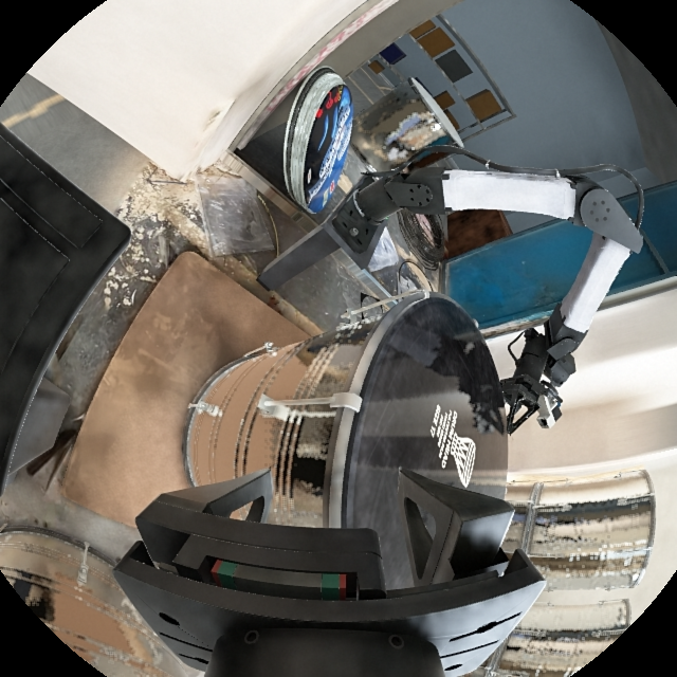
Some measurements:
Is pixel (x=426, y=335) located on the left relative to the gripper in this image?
No
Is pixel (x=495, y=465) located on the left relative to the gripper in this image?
No
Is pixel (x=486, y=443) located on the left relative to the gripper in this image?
No
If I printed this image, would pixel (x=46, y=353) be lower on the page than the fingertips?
No
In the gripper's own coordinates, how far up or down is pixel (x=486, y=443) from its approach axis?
Down: 9.0 cm
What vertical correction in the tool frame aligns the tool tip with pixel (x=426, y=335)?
Up: 6.7 cm
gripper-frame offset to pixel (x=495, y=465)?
Right: 24.8 cm / down: 14.3 cm / forward: 21.8 cm
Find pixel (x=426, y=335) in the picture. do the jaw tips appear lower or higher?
Lower
